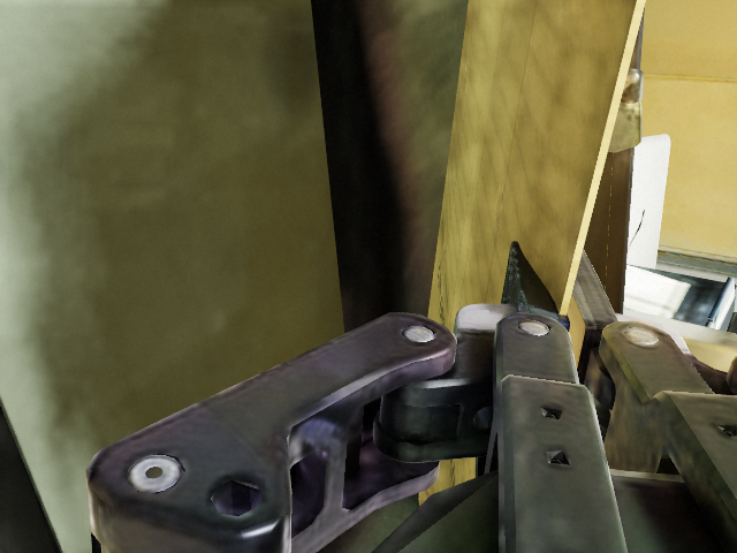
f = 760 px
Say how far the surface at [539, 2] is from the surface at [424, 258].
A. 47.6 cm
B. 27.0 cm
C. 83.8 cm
B.

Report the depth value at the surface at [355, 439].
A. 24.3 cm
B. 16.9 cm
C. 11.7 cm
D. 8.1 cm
C.

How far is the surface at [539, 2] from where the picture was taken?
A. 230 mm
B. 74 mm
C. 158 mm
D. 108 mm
C.

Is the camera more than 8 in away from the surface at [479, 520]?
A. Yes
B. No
B.

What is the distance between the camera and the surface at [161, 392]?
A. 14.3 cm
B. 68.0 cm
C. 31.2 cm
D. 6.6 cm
C.

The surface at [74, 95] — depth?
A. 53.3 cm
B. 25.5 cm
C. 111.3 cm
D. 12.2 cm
B.

